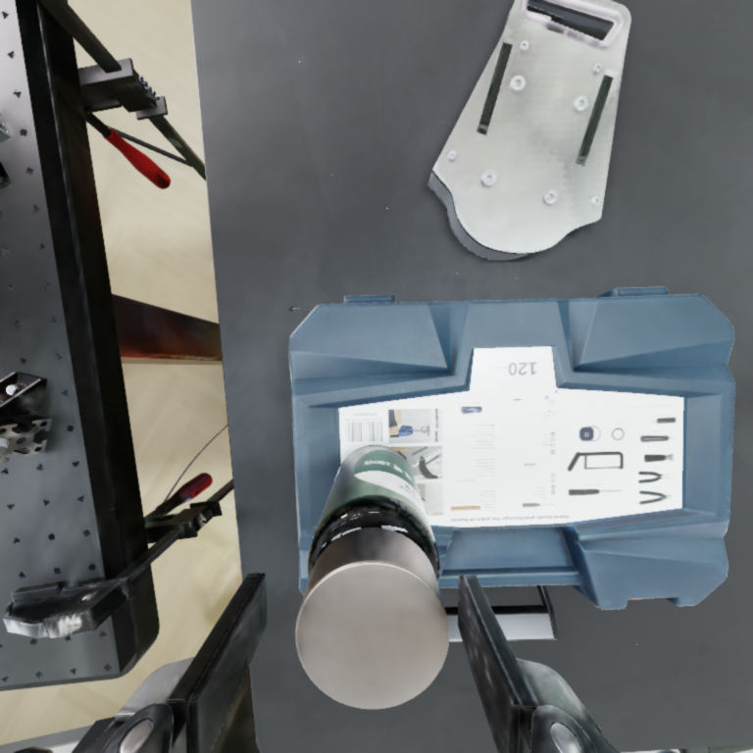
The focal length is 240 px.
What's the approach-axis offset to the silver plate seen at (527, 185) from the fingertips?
16.1 centimetres
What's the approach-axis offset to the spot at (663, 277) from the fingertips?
18.4 centimetres
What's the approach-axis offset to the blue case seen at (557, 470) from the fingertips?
9.7 centimetres
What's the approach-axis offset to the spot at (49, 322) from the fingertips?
9.6 centimetres
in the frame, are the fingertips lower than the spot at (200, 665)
no
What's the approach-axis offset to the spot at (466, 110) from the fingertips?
16.1 centimetres
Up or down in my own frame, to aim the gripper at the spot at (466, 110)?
up
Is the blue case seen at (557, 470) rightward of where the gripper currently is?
yes
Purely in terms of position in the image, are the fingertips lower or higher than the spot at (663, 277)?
lower
